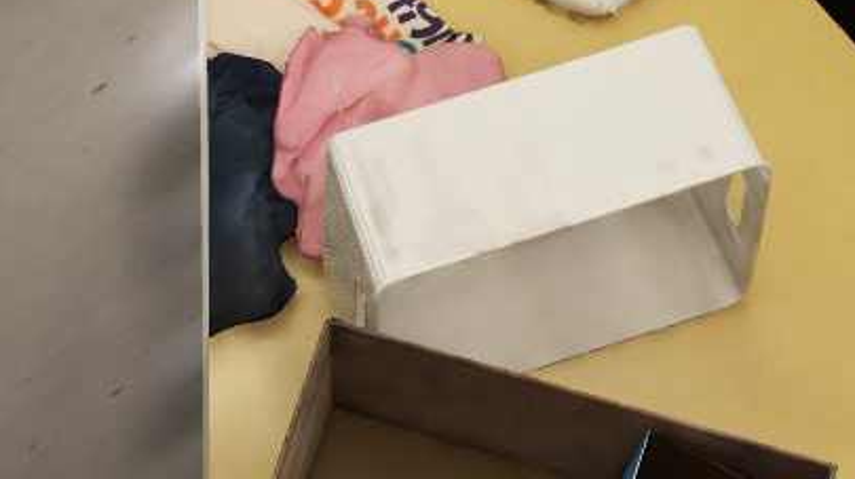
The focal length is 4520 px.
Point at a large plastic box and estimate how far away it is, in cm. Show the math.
Location: (522, 226)
Opposite edges: (329, 285), (757, 151)
Span in the image = √((757 − 329)² + (285 − 151)²) = 448 px
Actual span ≈ 42.5 cm
Distance = focal length × actual span / span in the image = 4520 × 42.5 / 448 = 428.8 cm
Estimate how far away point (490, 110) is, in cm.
407.7
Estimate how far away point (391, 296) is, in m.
4.288
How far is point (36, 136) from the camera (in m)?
2.806
